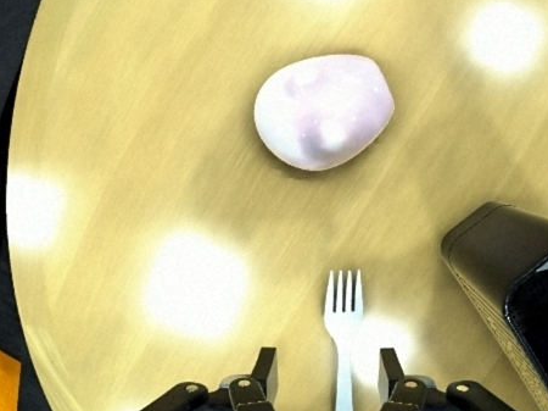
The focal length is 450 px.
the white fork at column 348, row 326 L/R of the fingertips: right
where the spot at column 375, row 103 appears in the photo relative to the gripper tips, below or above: above
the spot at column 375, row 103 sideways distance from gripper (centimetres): 3 right
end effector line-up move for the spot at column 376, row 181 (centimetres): 3 right, then 9 up
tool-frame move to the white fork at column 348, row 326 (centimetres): 1 right, then 1 down, then 9 forward
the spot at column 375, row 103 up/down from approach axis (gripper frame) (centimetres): 13 up
